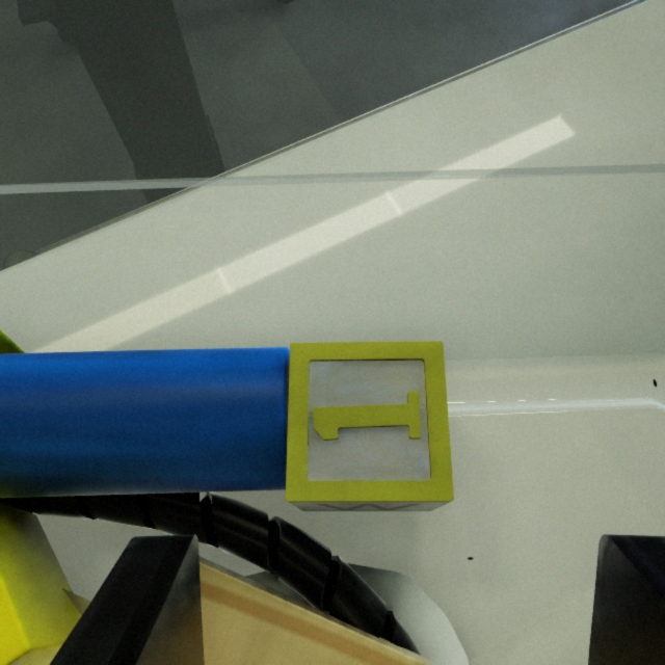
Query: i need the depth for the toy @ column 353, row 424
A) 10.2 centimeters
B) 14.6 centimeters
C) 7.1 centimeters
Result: A) 10.2 centimeters
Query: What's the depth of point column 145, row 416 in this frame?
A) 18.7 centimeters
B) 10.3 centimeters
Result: B) 10.3 centimeters
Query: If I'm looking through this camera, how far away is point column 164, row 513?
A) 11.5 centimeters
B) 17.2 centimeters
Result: A) 11.5 centimeters
